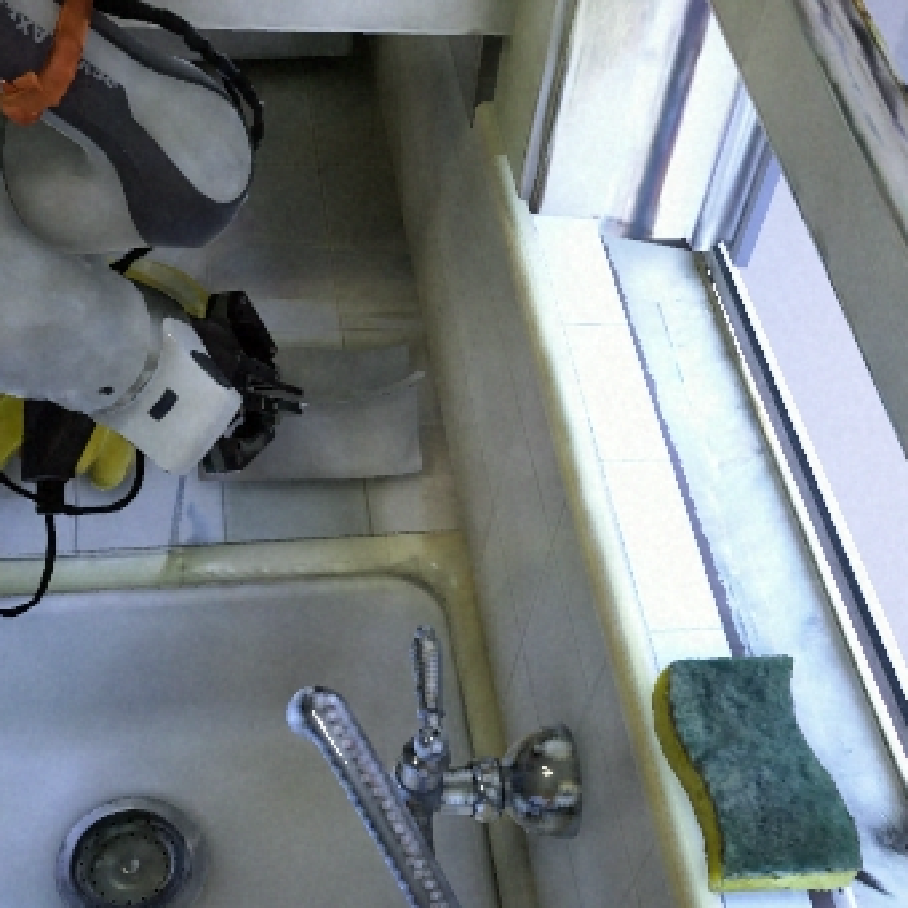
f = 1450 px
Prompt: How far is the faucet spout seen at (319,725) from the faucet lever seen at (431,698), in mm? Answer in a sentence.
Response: The actual distance between the faucet spout seen at (319,725) and the faucet lever seen at (431,698) is close to 65 mm.

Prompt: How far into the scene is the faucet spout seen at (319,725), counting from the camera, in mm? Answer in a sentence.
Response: The depth of the faucet spout seen at (319,725) is 782 mm.

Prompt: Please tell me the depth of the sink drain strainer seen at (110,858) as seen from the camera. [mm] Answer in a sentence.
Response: Seen from the camera, the sink drain strainer seen at (110,858) lies at a depth of 1128 mm.

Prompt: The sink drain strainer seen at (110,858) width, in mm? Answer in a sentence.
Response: The width across the sink drain strainer seen at (110,858) works out to 83 mm.

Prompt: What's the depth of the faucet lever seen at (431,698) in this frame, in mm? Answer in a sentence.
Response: The faucet lever seen at (431,698) lies at roughly 808 mm from the camera.

